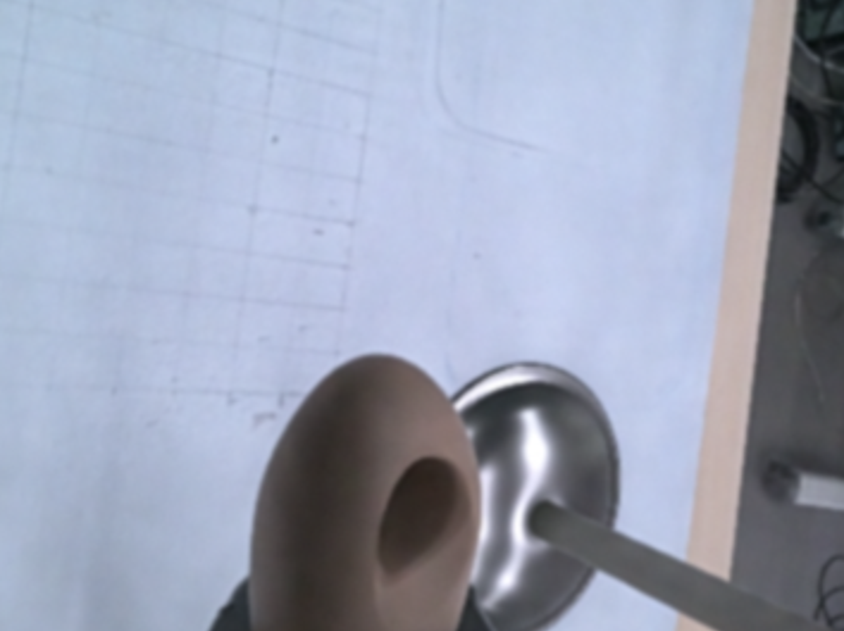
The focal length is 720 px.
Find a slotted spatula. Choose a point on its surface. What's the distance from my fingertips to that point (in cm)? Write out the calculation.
Where the fingertips would meet: at (355, 611), depth ≈ 9.6 cm
Slotted spatula: at (351, 575), depth ≈ 5.5 cm
Ahead = object depth - fingertip depth = 5.5 - 9.6 = -4.1 cm
Right of the fingertips ≈ -0.1 cm
Down from the fingertips ≈ -2.2 cm
Distance = sqrt(ahead^2 + right^2 + down^2) = sqrt((-4.1)^2 + (-0.1)^2 + (-2.2)^2) = 4.7 cm
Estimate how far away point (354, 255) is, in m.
0.329
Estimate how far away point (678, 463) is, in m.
0.439
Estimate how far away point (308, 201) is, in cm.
31.7
